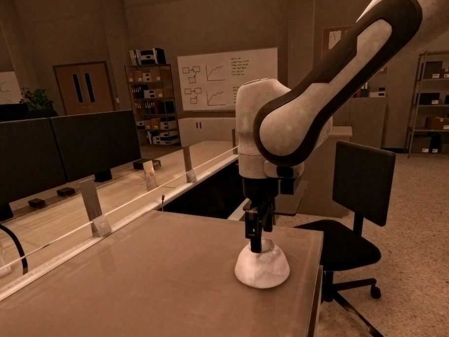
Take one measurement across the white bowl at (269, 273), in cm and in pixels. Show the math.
Actual size: about 11.0 cm
Edge pixels: (243, 248), (279, 284)
Size in pixels = sqrt((279 - 243)^2 + (284 - 248)^2) = 51 px
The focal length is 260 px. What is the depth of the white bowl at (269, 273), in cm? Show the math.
Distance = focal length * actual size / size in pixels = 260 * 11.0 / 51 = 56.1 cm
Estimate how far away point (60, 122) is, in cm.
136.5
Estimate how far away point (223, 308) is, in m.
0.52
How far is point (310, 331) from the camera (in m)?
0.60
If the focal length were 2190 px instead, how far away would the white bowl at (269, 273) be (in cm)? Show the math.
Distance = focal length * actual size / size in pixels = 2190 * 11.0 / 51 = 472.4 cm
